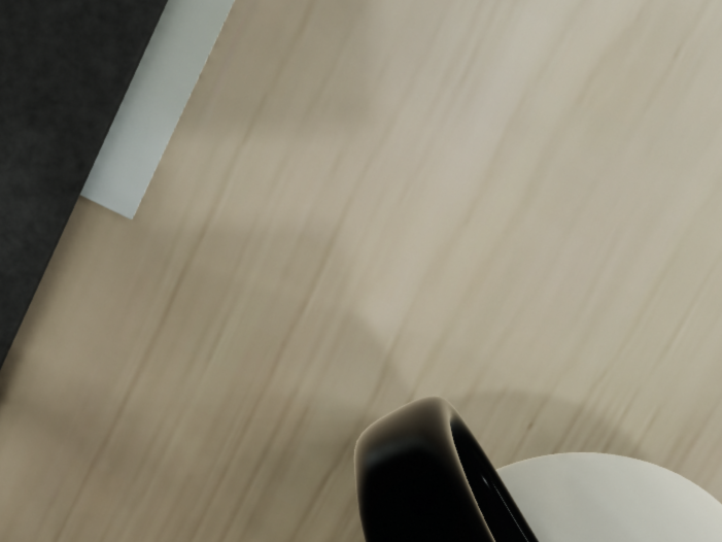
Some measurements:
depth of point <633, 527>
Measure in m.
About 0.169 metres.
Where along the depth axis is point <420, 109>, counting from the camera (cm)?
About 22.5 centimetres.
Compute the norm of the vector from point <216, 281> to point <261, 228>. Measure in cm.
About 1.6 centimetres.
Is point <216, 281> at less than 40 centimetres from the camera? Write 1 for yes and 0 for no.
1
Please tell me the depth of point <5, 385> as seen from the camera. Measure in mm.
About 243 millimetres.
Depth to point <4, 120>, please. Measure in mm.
About 222 millimetres.
